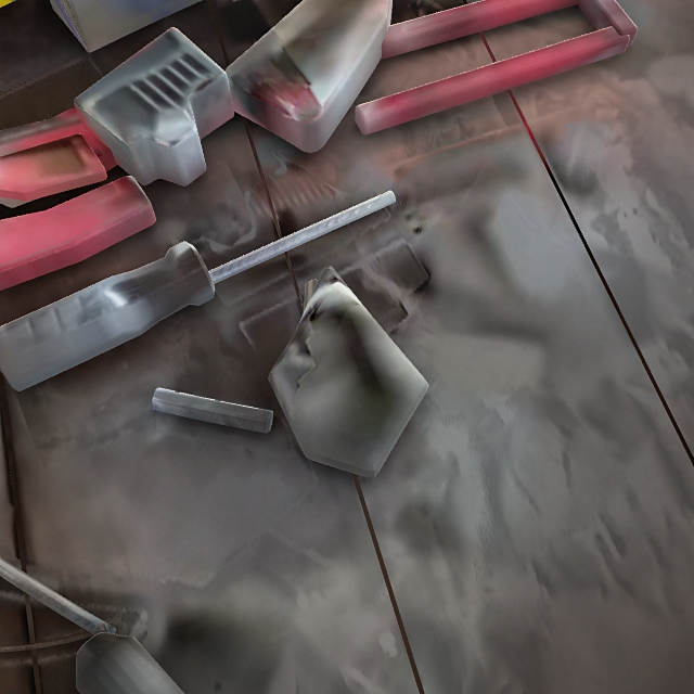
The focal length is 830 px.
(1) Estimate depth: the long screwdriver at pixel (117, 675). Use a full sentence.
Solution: Seen from the camera, the long screwdriver at pixel (117, 675) lies at a depth of 337 millimeters.
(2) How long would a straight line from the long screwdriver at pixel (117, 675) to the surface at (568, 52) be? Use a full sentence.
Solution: The actual distance between the long screwdriver at pixel (117, 675) and the surface at (568, 52) is close to 426 millimeters.
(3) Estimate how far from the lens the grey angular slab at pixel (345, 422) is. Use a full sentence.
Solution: From where the picture was taken, the grey angular slab at pixel (345, 422) is about 394 millimeters away.
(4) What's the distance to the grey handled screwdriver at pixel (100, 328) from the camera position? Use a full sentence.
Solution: From the viewpoint of this photo, the grey handled screwdriver at pixel (100, 328) is 409 millimeters away.
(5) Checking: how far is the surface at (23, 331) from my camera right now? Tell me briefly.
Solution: The surface at (23, 331) sits 401 millimeters from the camera.
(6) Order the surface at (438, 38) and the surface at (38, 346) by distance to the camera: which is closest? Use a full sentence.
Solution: Of the surface at (438, 38) and the surface at (38, 346), nearest the camera position is the surface at (38, 346).
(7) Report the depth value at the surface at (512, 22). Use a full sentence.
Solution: Relative to the camera, the surface at (512, 22) sits at a depth of 539 millimeters.
